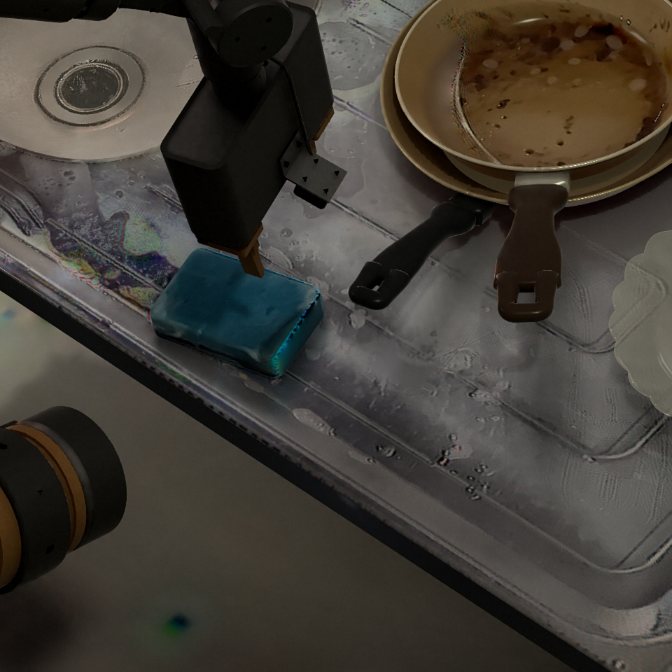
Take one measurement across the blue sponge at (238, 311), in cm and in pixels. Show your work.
Real span ≈ 11.1 cm
Edge pixels: (166, 286), (309, 337)
Apparent span = √((309 − 166)² + (337 − 286)²) = 152 px
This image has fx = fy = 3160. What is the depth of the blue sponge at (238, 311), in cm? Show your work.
Distance = focal length × real span ÷ apparent span = 3160 × 11.1 ÷ 152 = 230.8 cm
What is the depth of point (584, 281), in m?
2.25
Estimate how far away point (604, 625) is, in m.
2.05
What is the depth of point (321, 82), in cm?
211.4
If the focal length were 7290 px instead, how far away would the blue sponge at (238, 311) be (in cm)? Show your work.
Distance = focal length × real span ÷ apparent span = 7290 × 11.1 ÷ 152 = 532.4 cm
